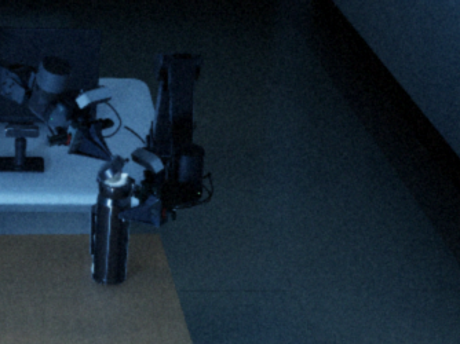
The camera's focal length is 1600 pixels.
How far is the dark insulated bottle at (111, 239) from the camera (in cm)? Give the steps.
Real size ~ 6.5 cm
Edges: (93, 238), (127, 240)
Size in pixels = sqrt((127 - 93)**2 + (240 - 238)**2) = 34 px
Distance from the camera = focal length * real size / size in pixels = 1600 * 6.5 / 34 = 305.9 cm
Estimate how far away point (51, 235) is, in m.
3.27
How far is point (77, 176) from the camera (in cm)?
359.0
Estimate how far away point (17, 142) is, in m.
3.58
